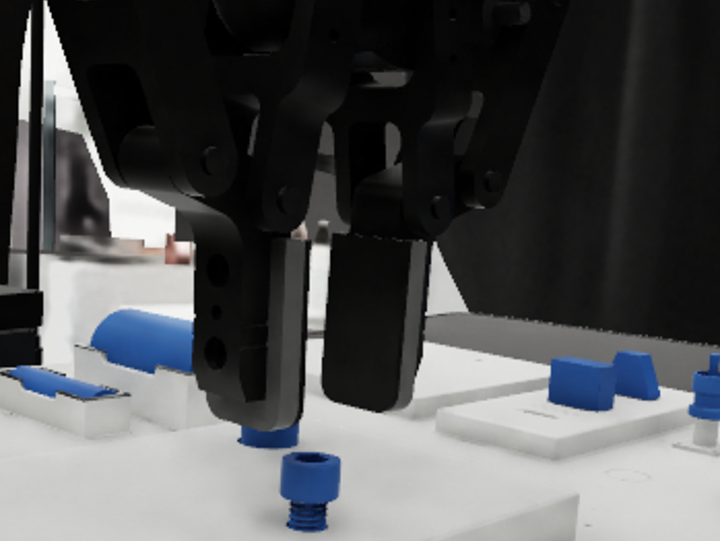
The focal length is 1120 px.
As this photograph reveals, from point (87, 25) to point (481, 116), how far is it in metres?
0.097

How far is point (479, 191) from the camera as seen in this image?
0.250m

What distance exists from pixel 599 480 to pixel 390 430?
8.1cm

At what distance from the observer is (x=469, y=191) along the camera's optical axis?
0.250 m

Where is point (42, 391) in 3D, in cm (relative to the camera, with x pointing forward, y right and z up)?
(37.1, -10.6, -4.0)

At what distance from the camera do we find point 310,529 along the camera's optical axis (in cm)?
23.4

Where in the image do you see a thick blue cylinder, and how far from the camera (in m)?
[135, 335], 0.395 m

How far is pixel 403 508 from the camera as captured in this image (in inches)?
9.97

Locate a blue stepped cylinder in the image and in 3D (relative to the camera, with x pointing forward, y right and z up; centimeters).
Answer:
(710,399), at (38.6, 12.2, -4.5)

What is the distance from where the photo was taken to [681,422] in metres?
0.423

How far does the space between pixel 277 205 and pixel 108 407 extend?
174mm

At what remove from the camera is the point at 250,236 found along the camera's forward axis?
0.683 feet

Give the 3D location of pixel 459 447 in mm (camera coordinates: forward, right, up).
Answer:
(374, 33, -60)

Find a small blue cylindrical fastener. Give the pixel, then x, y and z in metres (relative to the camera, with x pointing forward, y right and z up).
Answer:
[308,480], at (0.230, -0.011, -0.044)

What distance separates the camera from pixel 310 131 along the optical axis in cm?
21.0

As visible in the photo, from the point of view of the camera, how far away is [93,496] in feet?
0.813
